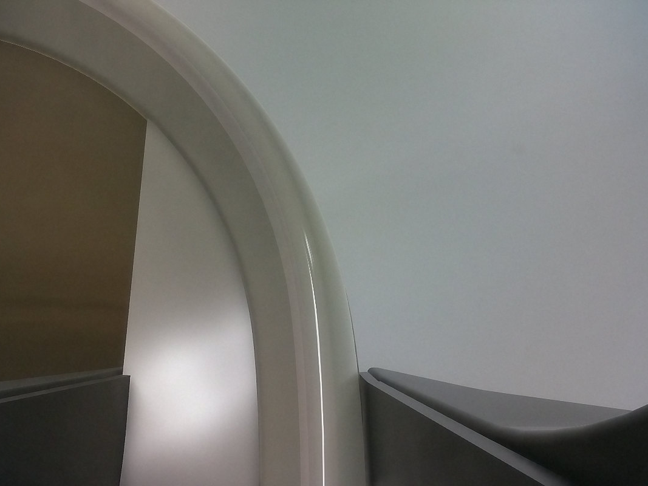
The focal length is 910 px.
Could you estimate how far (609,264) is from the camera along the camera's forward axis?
0.786 ft

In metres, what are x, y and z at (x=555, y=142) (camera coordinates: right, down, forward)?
(0.064, -0.028, 0.251)

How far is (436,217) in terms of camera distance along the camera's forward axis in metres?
0.245

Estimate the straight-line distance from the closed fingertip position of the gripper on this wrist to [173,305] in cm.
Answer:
1.7

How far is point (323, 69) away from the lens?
0.259 m

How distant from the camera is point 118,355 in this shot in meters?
0.214

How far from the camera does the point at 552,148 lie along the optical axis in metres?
0.250

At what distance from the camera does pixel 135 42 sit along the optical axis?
0.092 meters

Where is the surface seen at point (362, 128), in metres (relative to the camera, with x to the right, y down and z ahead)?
(0.011, -0.032, 0.253)

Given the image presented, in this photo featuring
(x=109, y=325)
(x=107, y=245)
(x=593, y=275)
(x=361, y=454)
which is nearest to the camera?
(x=361, y=454)

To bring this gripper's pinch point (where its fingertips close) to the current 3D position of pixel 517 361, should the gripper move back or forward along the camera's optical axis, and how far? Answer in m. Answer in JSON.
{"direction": "forward", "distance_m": 0.132}

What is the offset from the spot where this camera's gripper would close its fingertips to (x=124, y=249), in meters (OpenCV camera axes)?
(-0.031, -0.016, 0.078)

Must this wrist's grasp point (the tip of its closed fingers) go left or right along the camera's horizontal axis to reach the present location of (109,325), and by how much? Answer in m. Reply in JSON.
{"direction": "left", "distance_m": 0.042}

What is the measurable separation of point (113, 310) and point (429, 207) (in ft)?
0.290

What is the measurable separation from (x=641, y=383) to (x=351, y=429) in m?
0.172

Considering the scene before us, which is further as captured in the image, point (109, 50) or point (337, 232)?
point (337, 232)

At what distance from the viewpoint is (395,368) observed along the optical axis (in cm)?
23.2

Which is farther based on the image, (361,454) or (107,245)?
(107,245)

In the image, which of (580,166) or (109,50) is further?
(580,166)

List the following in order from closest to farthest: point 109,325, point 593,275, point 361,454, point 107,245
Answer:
point 361,454 → point 107,245 → point 109,325 → point 593,275

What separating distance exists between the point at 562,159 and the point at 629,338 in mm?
52

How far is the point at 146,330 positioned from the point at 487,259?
165 millimetres

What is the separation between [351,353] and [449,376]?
15.4cm

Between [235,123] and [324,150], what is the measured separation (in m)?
0.167

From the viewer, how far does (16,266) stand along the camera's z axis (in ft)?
0.625

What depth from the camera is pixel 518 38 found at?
261 mm

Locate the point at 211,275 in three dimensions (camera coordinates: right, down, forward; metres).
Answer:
(-0.011, 0.003, 0.090)
